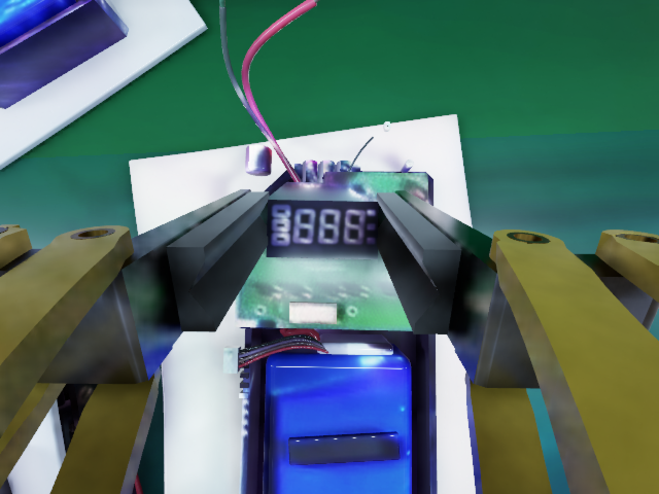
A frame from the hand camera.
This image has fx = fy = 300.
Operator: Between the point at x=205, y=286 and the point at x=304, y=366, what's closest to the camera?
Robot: the point at x=205, y=286
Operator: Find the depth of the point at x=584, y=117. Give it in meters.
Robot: 0.199 m
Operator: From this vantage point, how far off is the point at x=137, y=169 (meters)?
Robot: 0.191 m
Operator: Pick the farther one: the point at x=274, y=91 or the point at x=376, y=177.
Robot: the point at x=274, y=91
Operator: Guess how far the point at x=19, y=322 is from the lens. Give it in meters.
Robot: 0.026 m
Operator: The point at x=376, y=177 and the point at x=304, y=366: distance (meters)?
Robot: 0.098 m
